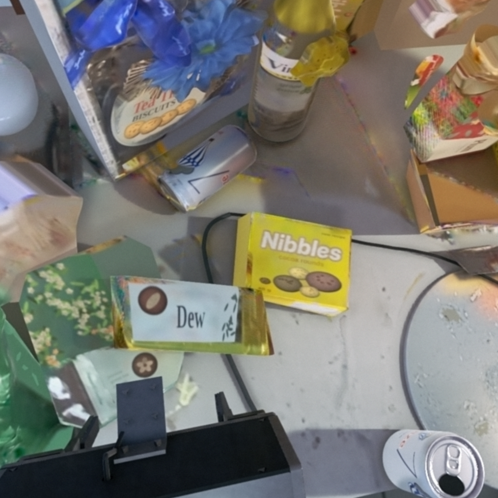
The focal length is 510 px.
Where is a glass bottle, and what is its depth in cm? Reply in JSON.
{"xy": [309, 17], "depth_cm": 48.5}
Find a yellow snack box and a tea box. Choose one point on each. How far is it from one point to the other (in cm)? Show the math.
Yellow snack box: pixel (298, 249), depth ≈ 55.8 cm
Tea box: pixel (207, 318), depth ≈ 48.0 cm
Gap across the image ≈ 10.5 cm
Depth gap = 55.8 − 48.0 = 7.8 cm
Total distance = √(gap across the image² + depth gap²) = √(10.5² + 7.8²) = 13.1 cm
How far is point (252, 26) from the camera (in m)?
0.521
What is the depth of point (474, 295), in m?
0.624
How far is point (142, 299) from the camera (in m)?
0.469
